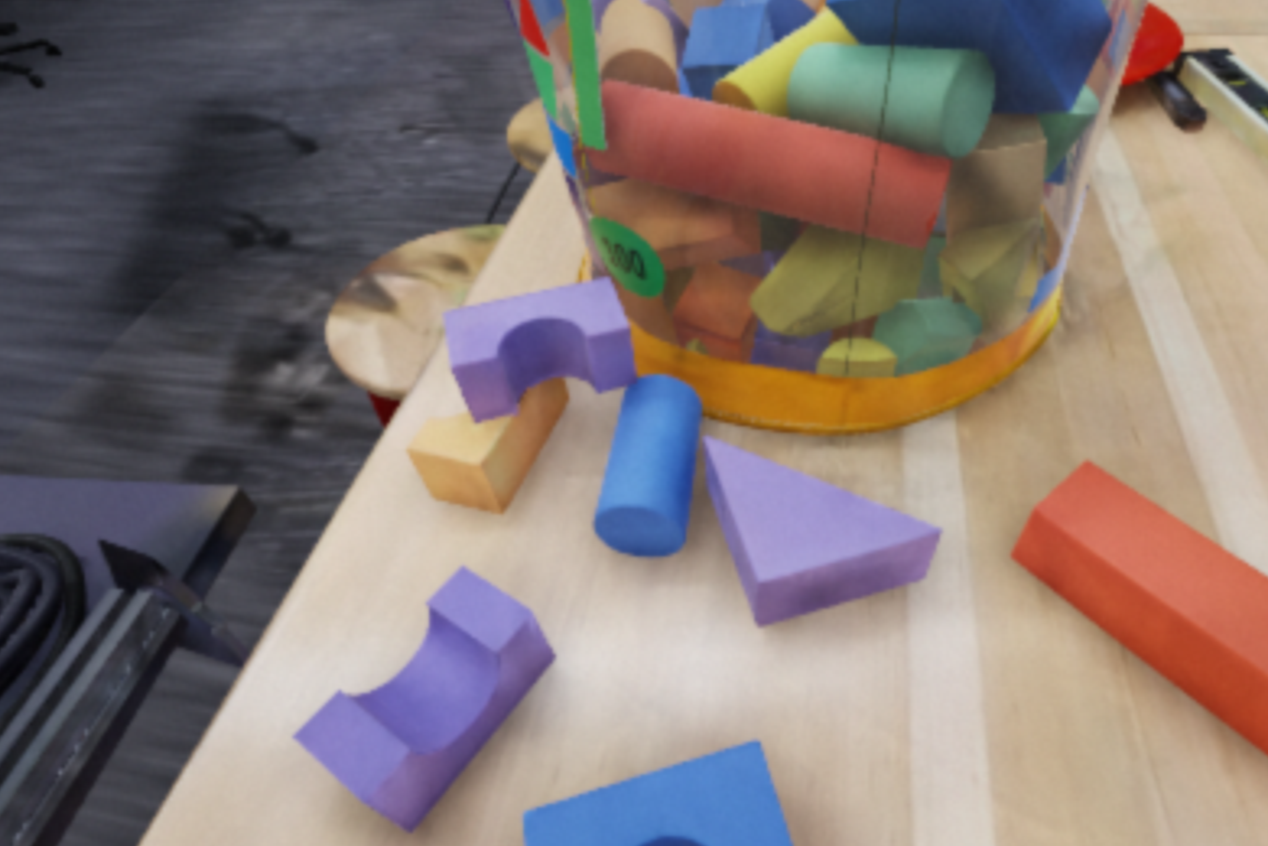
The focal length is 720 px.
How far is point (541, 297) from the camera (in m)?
0.323
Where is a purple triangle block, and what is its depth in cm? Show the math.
Pixel: (859, 554)
Opposite edges: (768, 624), (824, 481)
Size in the image = √((824 - 768)² + (624 - 481)²) = 154 px
Real size ≈ 6.1 cm
Depth = focal length · real size / size in the image = 720 · 6.1 / 154 = 28.5 cm
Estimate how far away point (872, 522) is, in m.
0.278
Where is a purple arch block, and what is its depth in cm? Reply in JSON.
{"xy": [365, 736], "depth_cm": 23.3}
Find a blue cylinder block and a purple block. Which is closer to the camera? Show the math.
Blue cylinder block: at (645, 515), depth ≈ 29.1 cm
Purple block: at (521, 349), depth ≈ 32.1 cm
Comparison: 29.1 < 32.1
Closer to the camera: blue cylinder block
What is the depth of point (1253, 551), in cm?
30.4
